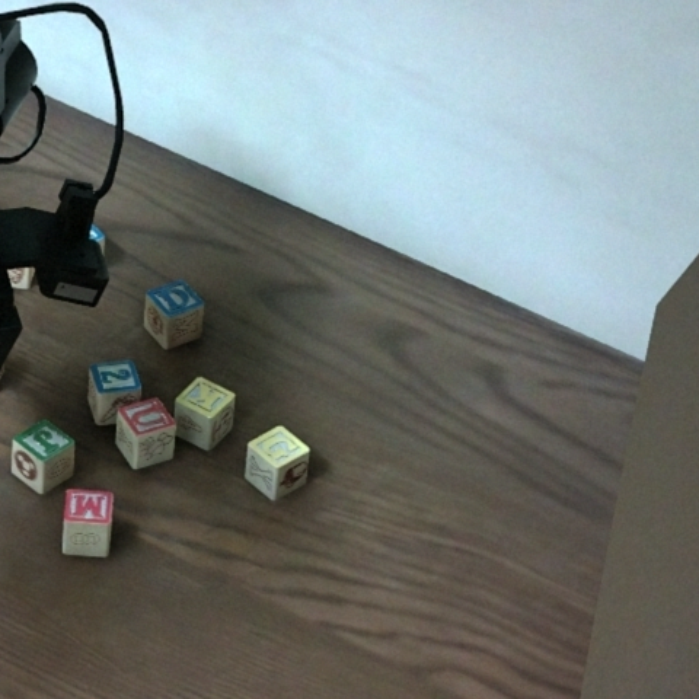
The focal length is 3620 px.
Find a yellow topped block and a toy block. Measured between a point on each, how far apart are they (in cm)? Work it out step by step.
Yellow topped block: pixel (273, 459), depth ≈ 236.4 cm
Toy block: pixel (114, 389), depth ≈ 240.8 cm
Difference in the image plane ≈ 11.4 cm
Depth difference = 240.8 - 236.4 = 4.4 cm
Straight-line distance = sqrt(difference in the image plane^2 + depth difference^2) = sqrt(11.4^2 + 4.4^2) = 12.2 cm
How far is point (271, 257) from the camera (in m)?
2.57
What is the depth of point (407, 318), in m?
2.53
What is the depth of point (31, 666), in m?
2.26
